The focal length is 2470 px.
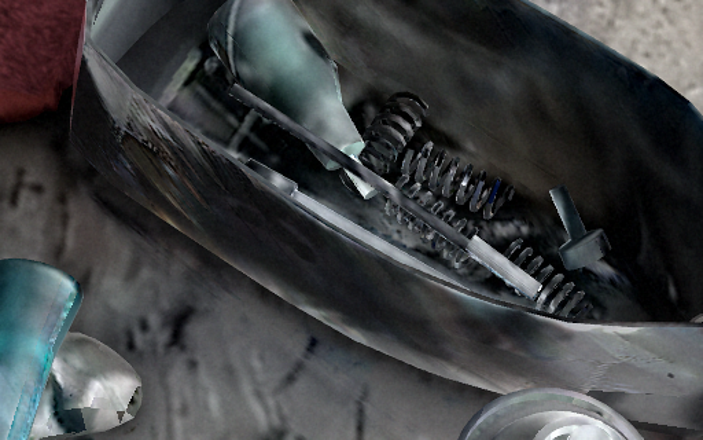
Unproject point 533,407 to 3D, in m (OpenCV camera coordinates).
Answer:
(0.056, 0.058, 0.759)

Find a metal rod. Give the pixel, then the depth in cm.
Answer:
(481, 248), 94.8 cm

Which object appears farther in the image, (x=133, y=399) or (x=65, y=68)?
(x=65, y=68)

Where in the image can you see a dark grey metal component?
(586, 250)

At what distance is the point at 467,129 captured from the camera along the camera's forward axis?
3.282 ft

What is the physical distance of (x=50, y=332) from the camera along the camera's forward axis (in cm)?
85.0

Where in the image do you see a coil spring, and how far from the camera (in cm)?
(565,289), 95.3 cm

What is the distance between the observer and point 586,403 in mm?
761

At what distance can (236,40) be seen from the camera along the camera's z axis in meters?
0.973

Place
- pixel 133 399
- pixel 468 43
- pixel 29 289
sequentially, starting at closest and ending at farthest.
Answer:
pixel 29 289 → pixel 133 399 → pixel 468 43

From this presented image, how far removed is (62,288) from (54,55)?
147 mm

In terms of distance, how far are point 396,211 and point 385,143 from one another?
2.7 centimetres

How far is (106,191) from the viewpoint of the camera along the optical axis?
3.160 ft

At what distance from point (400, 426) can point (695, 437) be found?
0.116m

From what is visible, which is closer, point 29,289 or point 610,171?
point 29,289

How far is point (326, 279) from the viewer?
902 mm

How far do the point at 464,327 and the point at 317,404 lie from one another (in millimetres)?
77

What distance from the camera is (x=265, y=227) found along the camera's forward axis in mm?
897

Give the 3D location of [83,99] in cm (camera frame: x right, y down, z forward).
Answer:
(-10.0, -4.5, 92.0)

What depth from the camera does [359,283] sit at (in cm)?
89.1
